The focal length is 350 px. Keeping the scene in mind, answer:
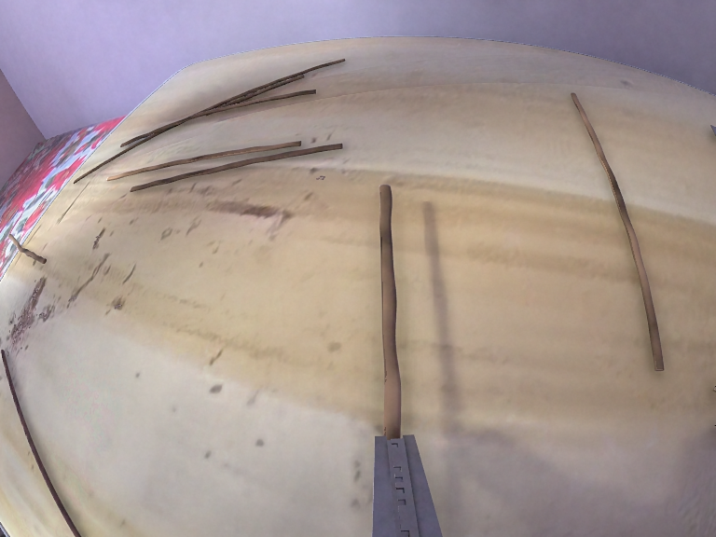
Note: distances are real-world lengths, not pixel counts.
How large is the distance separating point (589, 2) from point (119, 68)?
779mm

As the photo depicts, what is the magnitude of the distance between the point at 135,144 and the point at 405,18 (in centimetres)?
34.8

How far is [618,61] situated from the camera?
29.6 cm

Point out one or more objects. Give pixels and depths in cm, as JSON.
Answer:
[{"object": "loose stick", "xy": [335, 146], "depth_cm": 23.2}, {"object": "long thin wooden stick", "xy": [391, 421], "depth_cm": 10.9}]

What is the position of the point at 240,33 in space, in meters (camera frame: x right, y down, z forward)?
(-0.172, -0.347, 0.417)

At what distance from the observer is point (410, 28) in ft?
1.194

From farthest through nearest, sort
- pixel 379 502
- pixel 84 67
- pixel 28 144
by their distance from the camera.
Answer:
pixel 28 144, pixel 84 67, pixel 379 502

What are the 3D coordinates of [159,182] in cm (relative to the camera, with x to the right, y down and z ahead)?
(-16.2, -7.1, 25.0)

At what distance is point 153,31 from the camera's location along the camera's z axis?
426 mm

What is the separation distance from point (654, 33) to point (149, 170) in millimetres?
574

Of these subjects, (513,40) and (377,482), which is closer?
(377,482)

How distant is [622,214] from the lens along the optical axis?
0.533 feet

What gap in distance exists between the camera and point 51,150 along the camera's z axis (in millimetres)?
579

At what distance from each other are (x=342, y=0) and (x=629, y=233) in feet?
1.347

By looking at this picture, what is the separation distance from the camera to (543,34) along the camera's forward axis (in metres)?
0.312

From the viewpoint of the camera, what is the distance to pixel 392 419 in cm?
10.9

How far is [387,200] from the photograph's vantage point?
0.167 metres

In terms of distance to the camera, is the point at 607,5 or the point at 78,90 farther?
the point at 78,90
